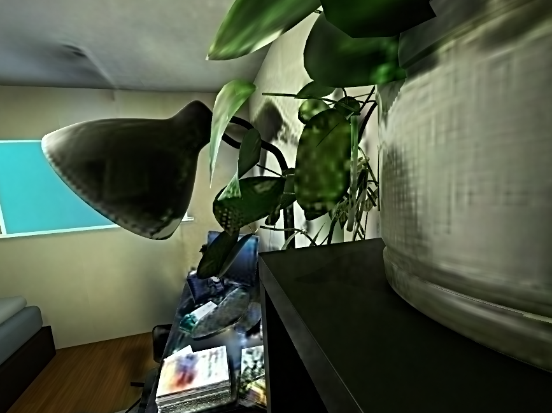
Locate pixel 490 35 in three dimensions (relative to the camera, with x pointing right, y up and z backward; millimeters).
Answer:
(104, 83, -122)

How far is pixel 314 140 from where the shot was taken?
0.31 m

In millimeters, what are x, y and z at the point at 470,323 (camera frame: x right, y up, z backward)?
(116, -71, -147)

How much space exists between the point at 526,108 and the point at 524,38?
0.03 m

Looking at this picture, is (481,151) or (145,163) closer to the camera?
(481,151)

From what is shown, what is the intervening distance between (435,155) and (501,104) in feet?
0.12

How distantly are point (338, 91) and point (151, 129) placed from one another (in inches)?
25.45

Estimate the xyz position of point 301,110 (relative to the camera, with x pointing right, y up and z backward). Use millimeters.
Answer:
(49, 188, -485)

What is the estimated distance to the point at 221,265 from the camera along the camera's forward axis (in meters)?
0.36

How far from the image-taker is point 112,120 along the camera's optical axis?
49.3cm

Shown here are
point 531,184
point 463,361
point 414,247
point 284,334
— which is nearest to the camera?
point 531,184

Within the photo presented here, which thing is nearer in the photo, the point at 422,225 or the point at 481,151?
the point at 481,151

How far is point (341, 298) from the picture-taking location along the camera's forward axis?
21.5cm

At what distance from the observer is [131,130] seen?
1.569 feet

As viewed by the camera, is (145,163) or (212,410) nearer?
(145,163)

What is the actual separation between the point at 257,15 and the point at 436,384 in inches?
11.85

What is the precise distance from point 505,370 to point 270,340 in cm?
25.9

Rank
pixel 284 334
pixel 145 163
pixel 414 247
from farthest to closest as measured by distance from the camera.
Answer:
pixel 145 163, pixel 284 334, pixel 414 247

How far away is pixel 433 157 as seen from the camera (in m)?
0.15

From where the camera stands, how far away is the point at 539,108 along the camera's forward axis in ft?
0.37

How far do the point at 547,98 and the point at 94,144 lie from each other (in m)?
0.56

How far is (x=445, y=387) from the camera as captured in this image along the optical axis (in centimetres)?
12.4

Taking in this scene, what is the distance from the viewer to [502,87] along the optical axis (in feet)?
0.40
